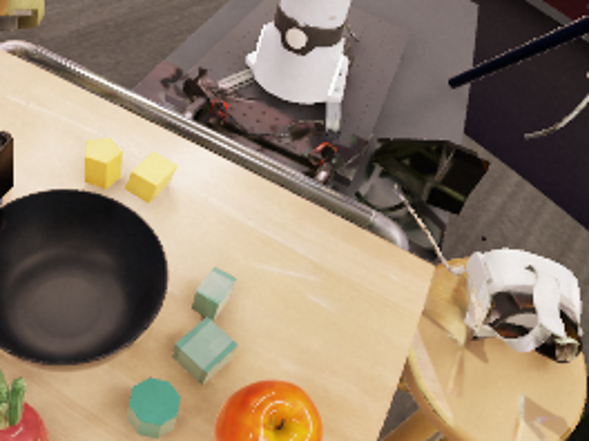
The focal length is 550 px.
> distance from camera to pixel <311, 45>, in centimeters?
83.8cm
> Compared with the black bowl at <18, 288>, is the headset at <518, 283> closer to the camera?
no
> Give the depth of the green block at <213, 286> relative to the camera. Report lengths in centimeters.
47.5cm
